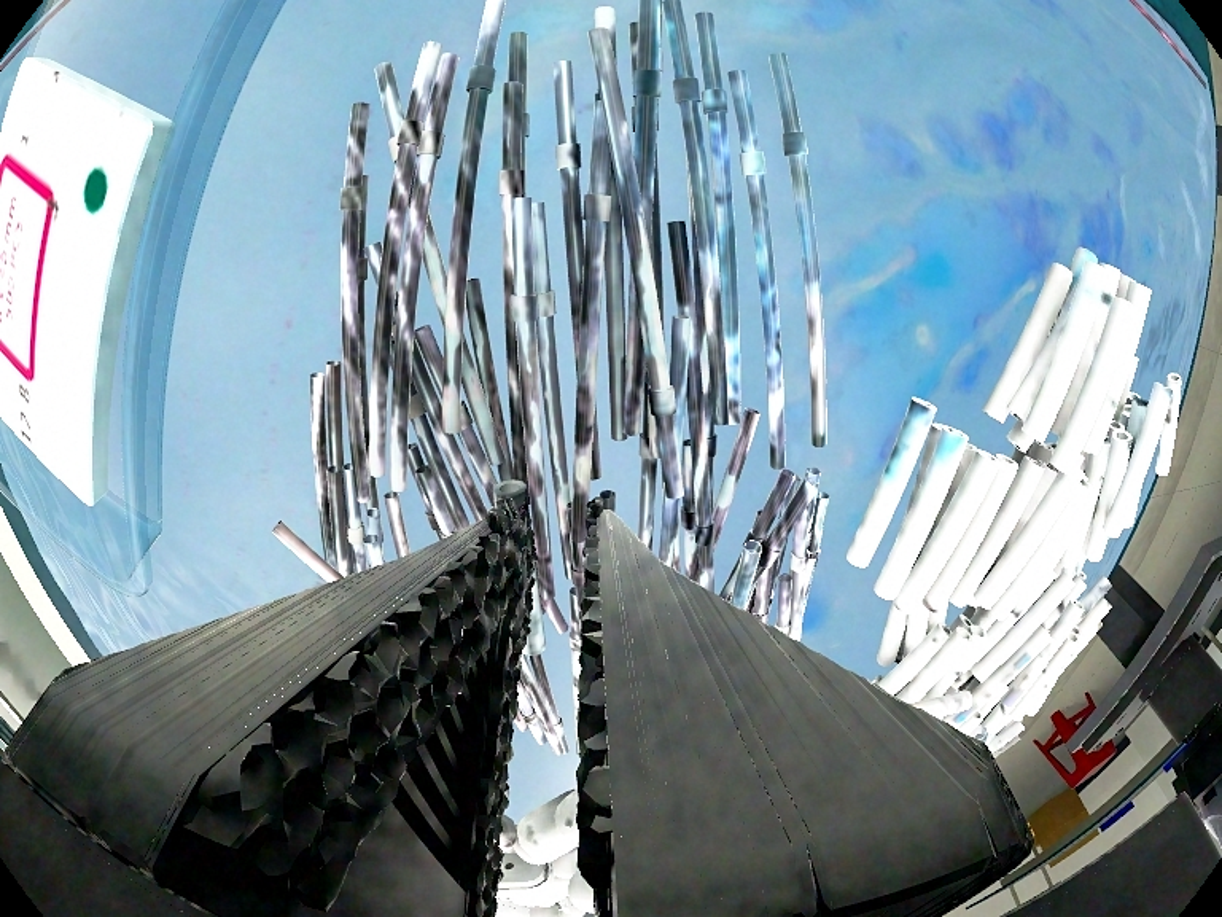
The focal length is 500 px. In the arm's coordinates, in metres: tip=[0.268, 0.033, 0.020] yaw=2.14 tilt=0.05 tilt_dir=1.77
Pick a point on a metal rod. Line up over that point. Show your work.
Metal rod: pixel (790, 123)
Spot straight below the gripper: (562, 511)
Error right in the image ≈ 0.040 m
Error up in the image ≈ 0.074 m
Image right, in the arm's axes = (cos(yaw), sin(yaw)) = (cos(2.14), sin(2.14)) = (-0.539, 0.842)
Image up, in the arm's axes = (-sin(yaw), cos(yaw)) = (-0.842, -0.539)
Move = error right × image right + error up × image up = 0.040 × (-0.539, 0.842) + 0.074 × (-0.842, -0.539) = (-0.084, -0.006) m
Target = tip + move = (0.268, 0.033) + (-0.084, -0.006) = (0.184, 0.027) m
Distance to move = √((-0.084)² + (-0.006)²) = 0.084 m
Lined up before moving (within 0.02 m)? 0.084 ≥ 0.02, so no
